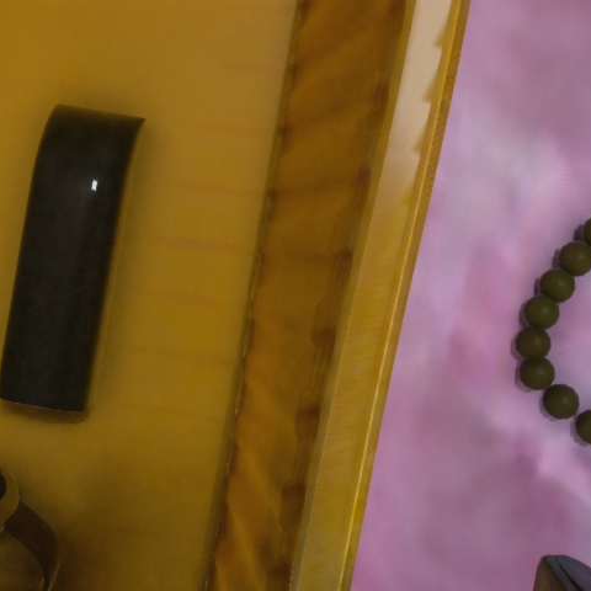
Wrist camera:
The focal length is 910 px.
Is the black curved bar's width bigger than 4 centimetres?
=> Nope
So how long's the black curved bar?
=> Roughly 7.0 centimetres
How far away from the viewer does the dark bead necklace near 549,282 sit?
=> Roughly 22.1 centimetres
